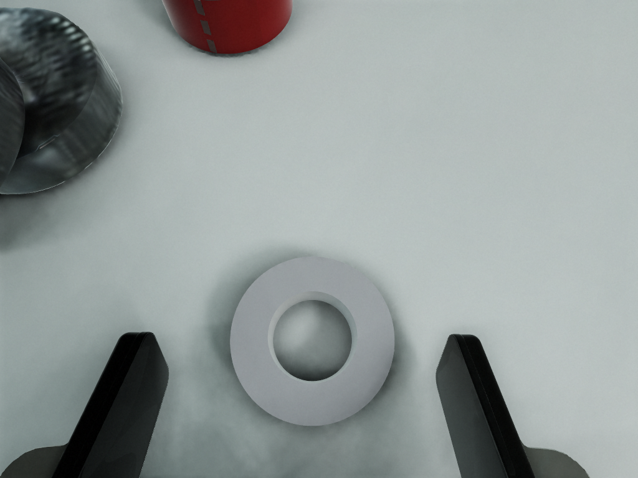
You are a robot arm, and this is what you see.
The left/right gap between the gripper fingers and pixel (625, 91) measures 5 inches to the right.
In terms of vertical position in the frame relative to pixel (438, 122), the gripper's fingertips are further down.
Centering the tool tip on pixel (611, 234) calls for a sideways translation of 4 inches to the right.
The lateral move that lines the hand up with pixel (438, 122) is 2 inches to the right.
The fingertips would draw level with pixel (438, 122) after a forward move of 3 inches.
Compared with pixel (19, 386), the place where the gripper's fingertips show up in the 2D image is higher.
